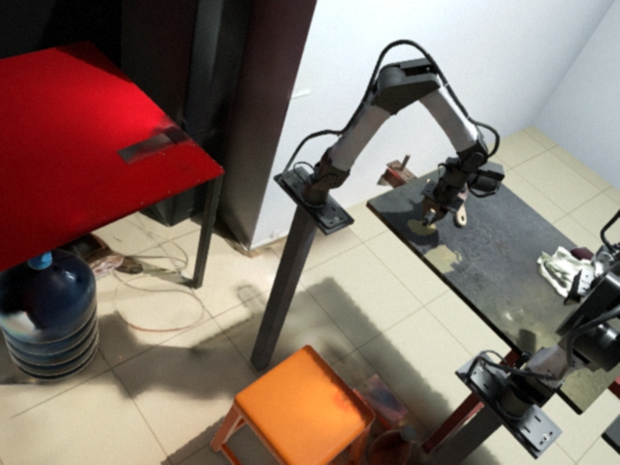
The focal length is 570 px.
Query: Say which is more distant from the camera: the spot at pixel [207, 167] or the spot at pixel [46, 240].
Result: spot at pixel [207, 167]
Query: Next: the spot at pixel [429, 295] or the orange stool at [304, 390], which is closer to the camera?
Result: orange stool at [304, 390]
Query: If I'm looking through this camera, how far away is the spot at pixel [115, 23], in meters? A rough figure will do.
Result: 2.2
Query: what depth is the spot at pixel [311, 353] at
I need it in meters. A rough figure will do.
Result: 1.7
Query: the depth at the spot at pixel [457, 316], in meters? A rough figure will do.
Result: 2.5
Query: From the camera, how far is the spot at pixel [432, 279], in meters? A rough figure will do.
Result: 2.6
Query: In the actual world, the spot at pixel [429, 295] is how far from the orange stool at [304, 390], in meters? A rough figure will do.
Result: 1.0
